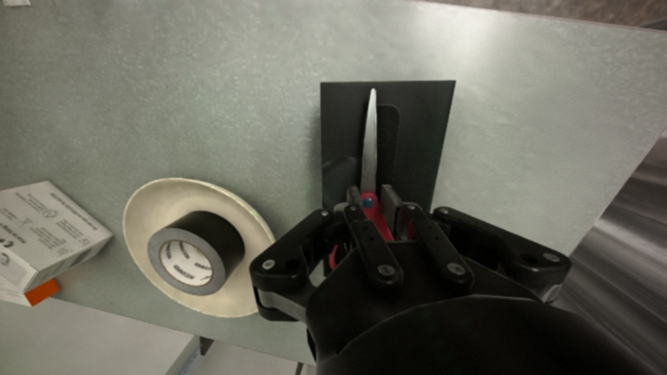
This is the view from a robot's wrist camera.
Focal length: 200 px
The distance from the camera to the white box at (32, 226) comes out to 0.296 m.
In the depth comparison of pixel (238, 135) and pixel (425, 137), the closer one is pixel (425, 137).
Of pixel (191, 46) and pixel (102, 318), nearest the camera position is pixel (191, 46).
